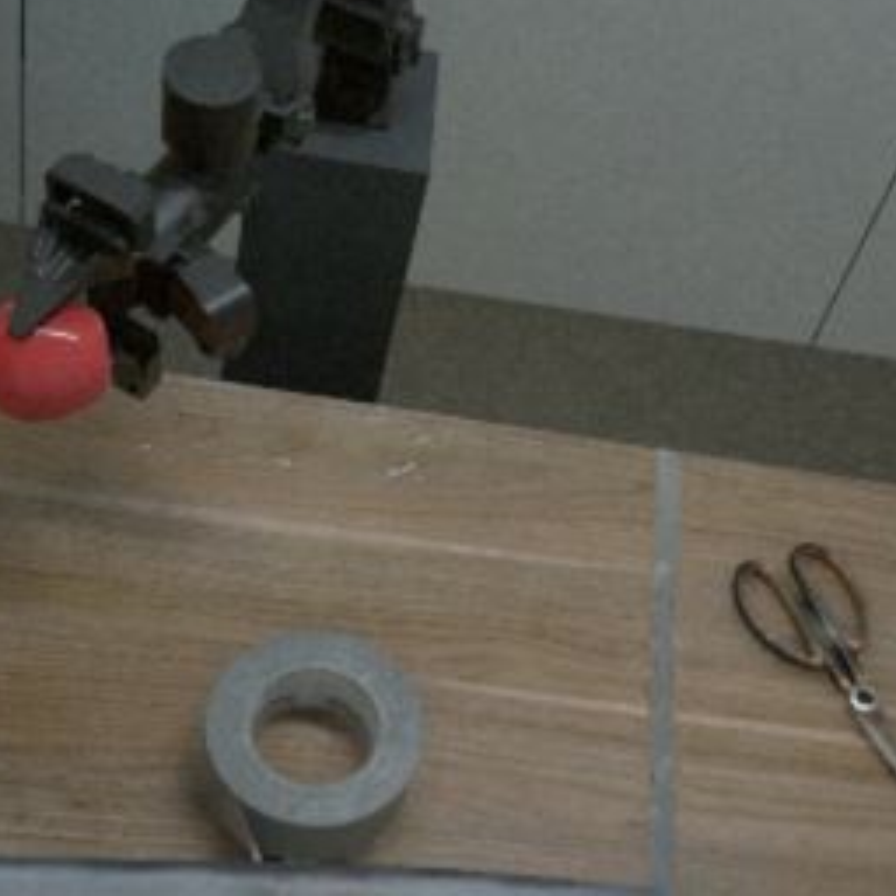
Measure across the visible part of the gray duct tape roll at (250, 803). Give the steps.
Real span ≈ 13.4 cm
Opposite edges: (199, 745), (422, 745)
Span in the image = 422 - 199 = 223 px
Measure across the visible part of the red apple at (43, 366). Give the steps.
Real span ≈ 5.8 cm
Opposite edges: (43, 326), (43, 423)
Span in the image = 423 - 326 = 97 px
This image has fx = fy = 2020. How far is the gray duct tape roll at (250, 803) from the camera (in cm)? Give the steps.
Depth = focal length × real span / span in the image = 2020 × 13.4 / 223 = 121.4 cm
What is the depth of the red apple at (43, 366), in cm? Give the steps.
Depth = focal length × real span / span in the image = 2020 × 5.8 / 97 = 120.8 cm
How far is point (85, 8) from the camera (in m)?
2.28
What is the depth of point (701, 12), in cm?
228.6
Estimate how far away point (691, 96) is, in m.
2.39
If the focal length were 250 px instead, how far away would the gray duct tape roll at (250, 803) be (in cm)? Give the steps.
Depth = focal length × real span / span in the image = 250 × 13.4 / 223 = 15.0 cm
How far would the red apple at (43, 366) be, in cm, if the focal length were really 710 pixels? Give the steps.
Depth = focal length × real span / span in the image = 710 × 5.8 / 97 = 42.5 cm
